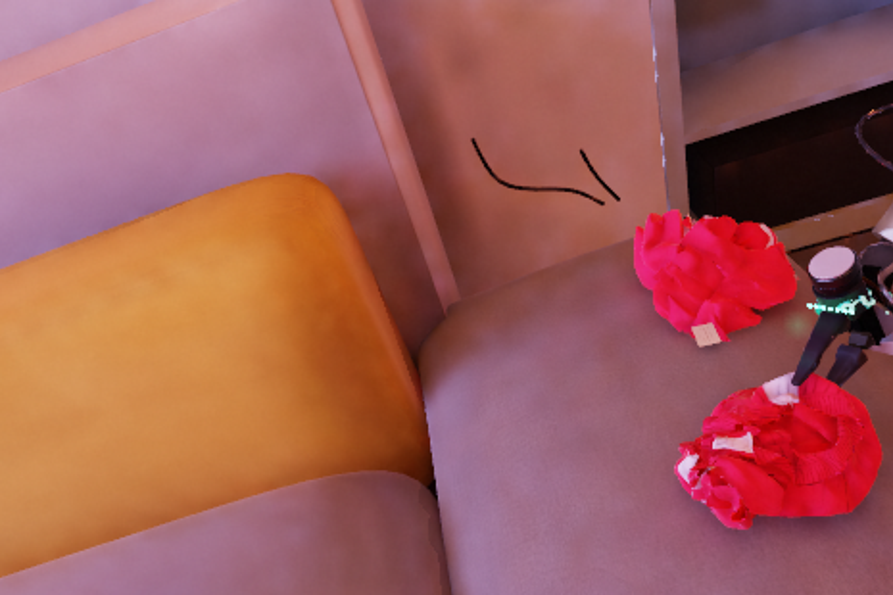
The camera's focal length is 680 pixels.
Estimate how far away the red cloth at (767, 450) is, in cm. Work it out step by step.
Real size ≈ 18.0 cm
Endpoints: (674, 466), (875, 433)
Apparent size = √((875 − 674)² + (466 − 433)²) = 204 px
Depth = focal length × real size ÷ apparent size = 680 × 18.0 ÷ 204 = 60.0 cm
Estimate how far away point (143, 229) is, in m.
0.958
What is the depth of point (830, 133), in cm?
136.3
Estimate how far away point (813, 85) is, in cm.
132.6
